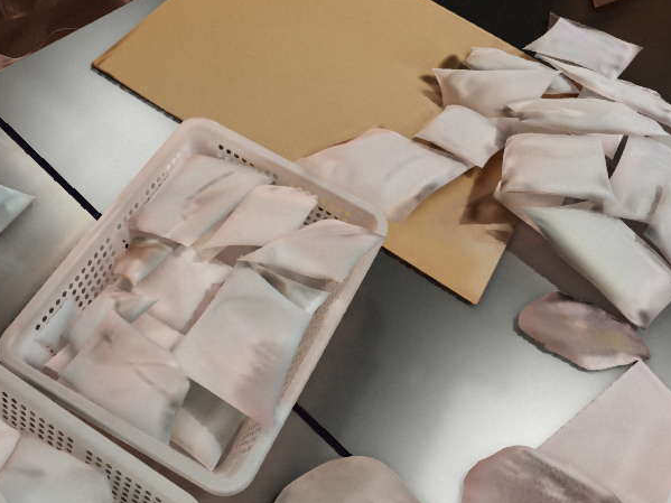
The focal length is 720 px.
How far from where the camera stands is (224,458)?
815 mm

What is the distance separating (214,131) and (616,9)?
910 millimetres

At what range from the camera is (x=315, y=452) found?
0.862 m

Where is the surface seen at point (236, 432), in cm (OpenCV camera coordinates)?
(-11.4, 21.0, 83.0)

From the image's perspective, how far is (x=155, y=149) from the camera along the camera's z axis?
103.8cm

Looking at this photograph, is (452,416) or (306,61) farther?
(306,61)

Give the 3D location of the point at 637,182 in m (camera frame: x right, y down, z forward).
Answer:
(0.453, -0.104, 1.100)

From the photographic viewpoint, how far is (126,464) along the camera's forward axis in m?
0.703

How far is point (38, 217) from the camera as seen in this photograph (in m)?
0.945

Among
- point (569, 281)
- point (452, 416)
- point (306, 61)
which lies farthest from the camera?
point (306, 61)

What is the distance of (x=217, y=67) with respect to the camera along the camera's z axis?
1137mm

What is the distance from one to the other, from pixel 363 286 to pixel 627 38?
0.786m

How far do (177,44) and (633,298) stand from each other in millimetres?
785

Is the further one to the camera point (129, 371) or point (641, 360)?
point (641, 360)

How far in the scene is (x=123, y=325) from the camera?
0.778 m

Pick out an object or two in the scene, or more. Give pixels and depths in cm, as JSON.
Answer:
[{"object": "white envelope", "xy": [189, 193], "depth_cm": 90.2}, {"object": "white plastic basket", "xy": [201, 134], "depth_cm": 94.7}]

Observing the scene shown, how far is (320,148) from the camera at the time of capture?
109.5 centimetres

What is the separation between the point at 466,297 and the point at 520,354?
10.5 centimetres
